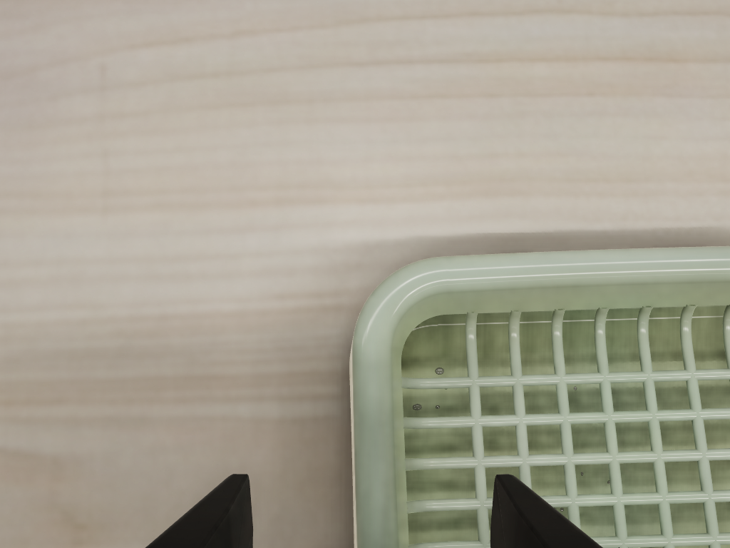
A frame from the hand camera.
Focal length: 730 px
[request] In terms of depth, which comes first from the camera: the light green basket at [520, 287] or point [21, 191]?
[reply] That's the light green basket at [520, 287].
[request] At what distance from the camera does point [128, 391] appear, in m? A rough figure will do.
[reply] Somewhere near 0.18m.
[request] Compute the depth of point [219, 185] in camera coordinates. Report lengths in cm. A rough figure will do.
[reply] It's roughly 19cm from the lens.
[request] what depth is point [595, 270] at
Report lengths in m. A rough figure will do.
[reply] Estimated at 0.15m.
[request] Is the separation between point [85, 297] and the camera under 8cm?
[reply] nope
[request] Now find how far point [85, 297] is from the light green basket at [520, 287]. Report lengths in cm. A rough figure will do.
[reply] approx 11cm
